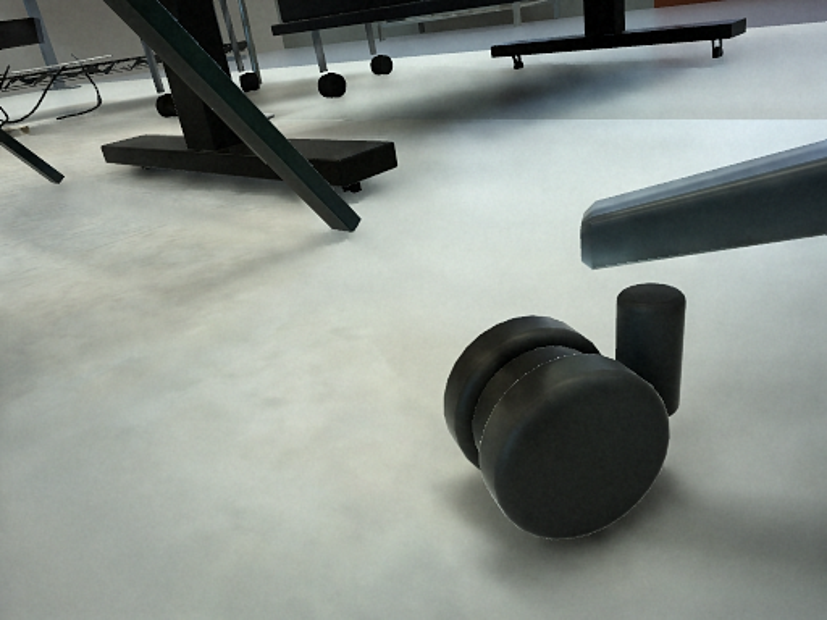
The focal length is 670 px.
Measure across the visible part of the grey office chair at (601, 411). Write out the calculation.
Actual size ≈ 7.8 cm
Edge pixels: (461, 450), (679, 391)
Size in the image = √((679 − 461)² + (450 − 391)²) = 226 px
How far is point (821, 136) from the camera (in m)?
0.668
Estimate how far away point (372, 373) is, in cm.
34.8
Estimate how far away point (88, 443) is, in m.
0.323
